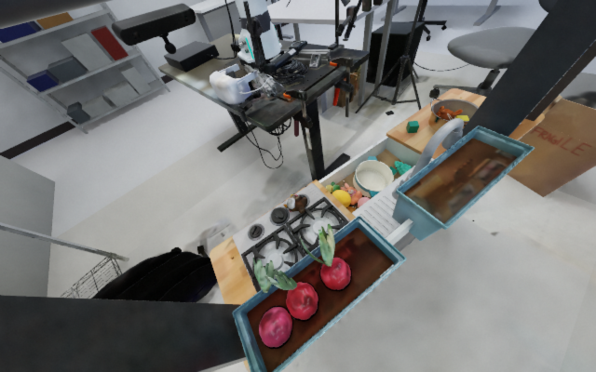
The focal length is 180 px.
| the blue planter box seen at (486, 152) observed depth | 15.3in |
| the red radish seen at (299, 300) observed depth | 10.6in |
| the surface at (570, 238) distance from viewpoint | 34.0in |
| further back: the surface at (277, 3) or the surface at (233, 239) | the surface at (277, 3) |
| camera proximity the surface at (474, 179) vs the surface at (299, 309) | the surface at (299, 309) |
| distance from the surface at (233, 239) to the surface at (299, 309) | 12.4in |
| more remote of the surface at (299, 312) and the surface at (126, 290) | the surface at (126, 290) |
